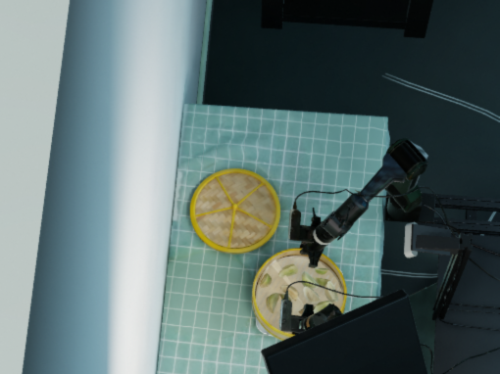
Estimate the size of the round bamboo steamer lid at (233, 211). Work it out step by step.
Actual size ≈ 25.8 cm
Opposite edges: (190, 211), (280, 211)
Apparent size = 280 − 190 = 90 px
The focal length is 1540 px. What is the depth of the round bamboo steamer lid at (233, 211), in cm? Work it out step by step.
Depth = focal length × actual size / apparent size = 1540 × 25.8 / 90 = 441.5 cm
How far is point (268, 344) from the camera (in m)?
4.309
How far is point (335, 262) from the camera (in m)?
4.375
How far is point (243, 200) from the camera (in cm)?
440.5
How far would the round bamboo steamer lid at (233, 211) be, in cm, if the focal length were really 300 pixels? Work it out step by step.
Depth = focal length × actual size / apparent size = 300 × 25.8 / 90 = 86.0 cm
